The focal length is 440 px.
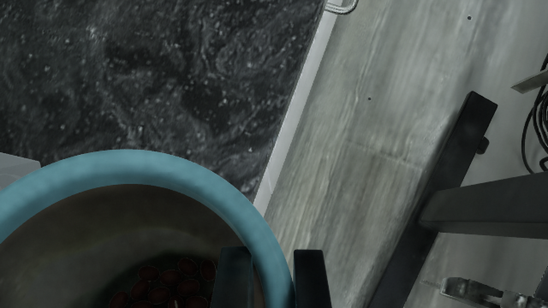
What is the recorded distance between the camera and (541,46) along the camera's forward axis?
1161mm

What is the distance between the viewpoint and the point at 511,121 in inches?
44.60

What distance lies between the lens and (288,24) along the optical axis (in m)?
0.261

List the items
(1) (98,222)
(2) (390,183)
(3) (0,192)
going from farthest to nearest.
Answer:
(2) (390,183) > (1) (98,222) > (3) (0,192)

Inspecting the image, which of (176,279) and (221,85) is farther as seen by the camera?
(221,85)

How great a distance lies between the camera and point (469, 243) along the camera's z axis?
109.1 cm

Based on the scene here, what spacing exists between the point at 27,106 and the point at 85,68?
3.9 centimetres

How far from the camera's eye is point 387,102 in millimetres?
1141

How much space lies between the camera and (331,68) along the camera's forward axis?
1155mm

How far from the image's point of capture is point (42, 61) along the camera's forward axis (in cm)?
25.8

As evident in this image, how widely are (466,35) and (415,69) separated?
0.166m

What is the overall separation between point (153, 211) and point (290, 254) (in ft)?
3.235

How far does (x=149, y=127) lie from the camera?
9.94 inches

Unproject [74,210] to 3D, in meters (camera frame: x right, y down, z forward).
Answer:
(-0.054, 0.015, 0.120)

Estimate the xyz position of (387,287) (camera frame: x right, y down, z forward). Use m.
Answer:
(0.255, 0.300, 0.995)

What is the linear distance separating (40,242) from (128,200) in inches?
1.00

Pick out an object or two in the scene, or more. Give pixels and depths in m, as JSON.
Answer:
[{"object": "red bean", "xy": [170, 278], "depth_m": 0.166}]
